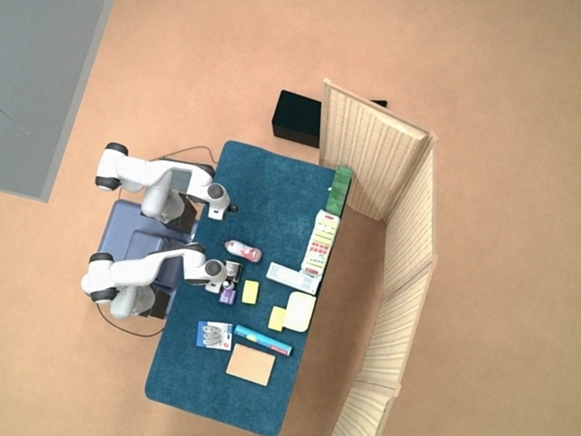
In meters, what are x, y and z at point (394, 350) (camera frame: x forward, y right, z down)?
(3.009, 0.447, 0.572)

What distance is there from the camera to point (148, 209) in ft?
10.75

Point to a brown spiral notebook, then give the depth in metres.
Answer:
[255,363], 3.484 metres

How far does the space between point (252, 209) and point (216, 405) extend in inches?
39.60

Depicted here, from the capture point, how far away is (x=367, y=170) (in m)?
3.44

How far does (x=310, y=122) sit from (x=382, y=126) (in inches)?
60.34

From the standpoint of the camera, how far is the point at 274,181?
368.9 centimetres

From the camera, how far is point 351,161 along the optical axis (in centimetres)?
352.7

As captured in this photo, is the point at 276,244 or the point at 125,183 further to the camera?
the point at 276,244

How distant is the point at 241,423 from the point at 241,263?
79.6 cm

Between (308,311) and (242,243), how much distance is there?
1.594ft

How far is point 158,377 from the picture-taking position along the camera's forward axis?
3.49 m

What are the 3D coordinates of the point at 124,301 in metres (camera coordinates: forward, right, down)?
(3.184, -0.758, 0.382)

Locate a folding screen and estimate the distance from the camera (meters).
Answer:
(388,156), 3.081 meters

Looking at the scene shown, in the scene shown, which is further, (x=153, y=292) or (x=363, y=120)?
(x=153, y=292)

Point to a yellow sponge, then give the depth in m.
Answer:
[251,285], 3.541 m

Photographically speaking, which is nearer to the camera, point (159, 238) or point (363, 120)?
point (363, 120)

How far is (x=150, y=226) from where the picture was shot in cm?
399.9

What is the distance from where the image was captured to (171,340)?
3529 mm

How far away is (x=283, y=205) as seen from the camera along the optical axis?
12.008 ft
